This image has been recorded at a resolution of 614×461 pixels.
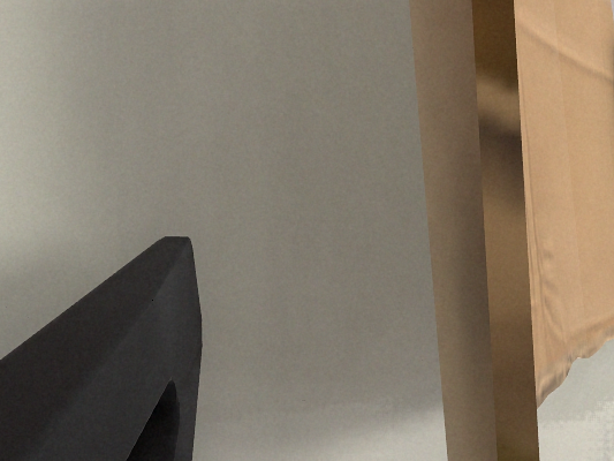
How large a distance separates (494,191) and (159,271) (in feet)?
0.097

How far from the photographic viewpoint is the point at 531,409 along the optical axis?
6.5 centimetres

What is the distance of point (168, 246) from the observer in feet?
0.242

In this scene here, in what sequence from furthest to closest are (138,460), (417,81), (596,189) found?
(596,189) > (417,81) > (138,460)

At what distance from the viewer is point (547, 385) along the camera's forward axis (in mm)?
161

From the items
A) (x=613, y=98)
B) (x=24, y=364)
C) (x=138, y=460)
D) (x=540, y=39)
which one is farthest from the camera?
(x=613, y=98)

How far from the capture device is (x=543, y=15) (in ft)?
0.607

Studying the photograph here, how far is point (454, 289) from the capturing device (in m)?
0.082

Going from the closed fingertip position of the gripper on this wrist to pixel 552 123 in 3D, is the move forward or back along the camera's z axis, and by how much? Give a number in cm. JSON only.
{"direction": "forward", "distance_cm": 10.1}

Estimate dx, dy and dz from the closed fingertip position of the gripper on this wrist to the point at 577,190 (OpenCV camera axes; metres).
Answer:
(0.058, -0.016, 0.118)

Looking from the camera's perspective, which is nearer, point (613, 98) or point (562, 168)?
point (562, 168)

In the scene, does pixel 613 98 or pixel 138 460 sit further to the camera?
pixel 613 98

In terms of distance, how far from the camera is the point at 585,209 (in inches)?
8.06

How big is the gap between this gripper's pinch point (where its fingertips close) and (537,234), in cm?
8.9

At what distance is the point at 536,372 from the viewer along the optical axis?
15.4 cm

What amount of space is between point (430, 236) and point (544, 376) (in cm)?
7.7

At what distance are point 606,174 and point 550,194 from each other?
59mm

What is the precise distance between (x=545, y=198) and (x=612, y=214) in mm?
66

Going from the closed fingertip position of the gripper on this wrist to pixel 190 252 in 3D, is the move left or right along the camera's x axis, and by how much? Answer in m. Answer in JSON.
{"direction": "left", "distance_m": 0.024}

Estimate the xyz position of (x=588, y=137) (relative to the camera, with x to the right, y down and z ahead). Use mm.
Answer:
(78, -26, 212)

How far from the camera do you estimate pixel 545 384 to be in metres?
0.159

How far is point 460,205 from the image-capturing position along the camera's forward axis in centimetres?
7.6

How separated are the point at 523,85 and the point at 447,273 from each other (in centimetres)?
9.2

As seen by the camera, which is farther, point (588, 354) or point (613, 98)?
point (613, 98)

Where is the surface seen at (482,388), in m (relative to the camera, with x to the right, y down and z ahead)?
(0.016, 0.015, 0.070)

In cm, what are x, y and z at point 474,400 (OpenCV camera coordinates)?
(1.6, 1.7, 7.5)
